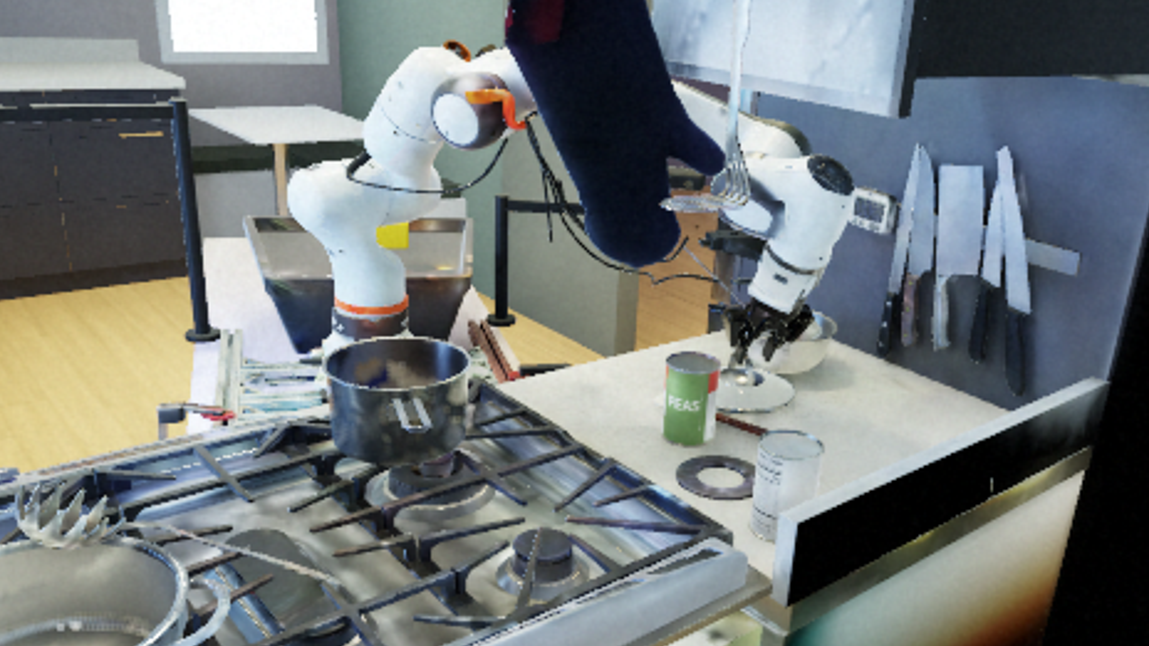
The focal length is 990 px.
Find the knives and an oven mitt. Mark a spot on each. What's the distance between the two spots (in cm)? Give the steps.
Knives: at (1016, 256), depth ≈ 149.0 cm
Oven mitt: at (635, 115), depth ≈ 104.6 cm
Offset in the image plane ≈ 55.6 cm
Depth offset = 149.0 − 104.6 = 44.4 cm
Distance = √(offset in the image plane² + depth offset²) = √(55.6² + 44.4²) = 71.2 cm
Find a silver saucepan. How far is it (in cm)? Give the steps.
Pixel: (404, 397)
Edge pixels: (329, 400), (467, 400)
Size in pixels = 467 − 329 = 138 px
True size ≈ 15.4 cm
Distance = focal length × true size ÷ size in pixels = 990 × 15.4 ÷ 138 = 110.5 cm
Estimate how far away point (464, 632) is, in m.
0.994
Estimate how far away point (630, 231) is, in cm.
109.7
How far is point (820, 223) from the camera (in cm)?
126.3
